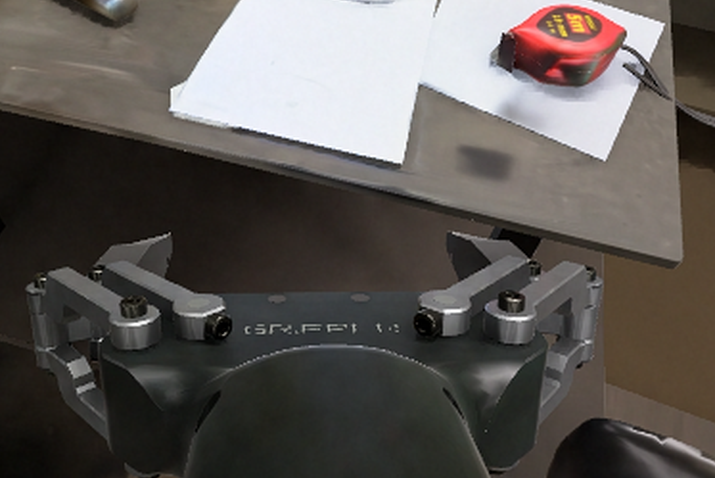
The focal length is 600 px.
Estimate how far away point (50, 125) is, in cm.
142.0
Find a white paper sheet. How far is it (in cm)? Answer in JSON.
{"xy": [319, 93], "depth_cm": 50.0}
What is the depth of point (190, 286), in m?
1.161
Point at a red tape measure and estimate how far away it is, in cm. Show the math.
Position in the image: (572, 58)
Endpoints: (579, 86), (589, 7)
Apparent span = √((589 - 579)² + (86 - 7)²) = 80 px
Physical span ≈ 6.8 cm
Distance = focal length × physical span / apparent span = 600 × 6.8 / 80 = 51.0 cm
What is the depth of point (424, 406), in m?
0.087
